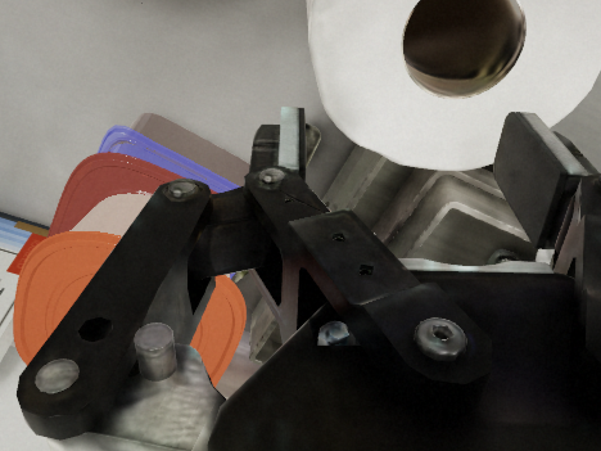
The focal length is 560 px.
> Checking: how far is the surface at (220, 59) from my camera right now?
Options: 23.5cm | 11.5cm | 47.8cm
47.8cm
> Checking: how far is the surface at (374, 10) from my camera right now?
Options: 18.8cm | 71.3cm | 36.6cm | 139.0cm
18.8cm
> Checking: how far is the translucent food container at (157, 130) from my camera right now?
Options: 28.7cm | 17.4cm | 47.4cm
47.4cm
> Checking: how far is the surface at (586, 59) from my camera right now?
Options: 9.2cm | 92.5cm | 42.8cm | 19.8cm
19.8cm
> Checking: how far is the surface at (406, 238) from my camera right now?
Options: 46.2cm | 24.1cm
46.2cm
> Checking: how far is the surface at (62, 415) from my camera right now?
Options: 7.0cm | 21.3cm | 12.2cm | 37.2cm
7.0cm
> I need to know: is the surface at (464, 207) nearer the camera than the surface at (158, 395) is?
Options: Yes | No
No
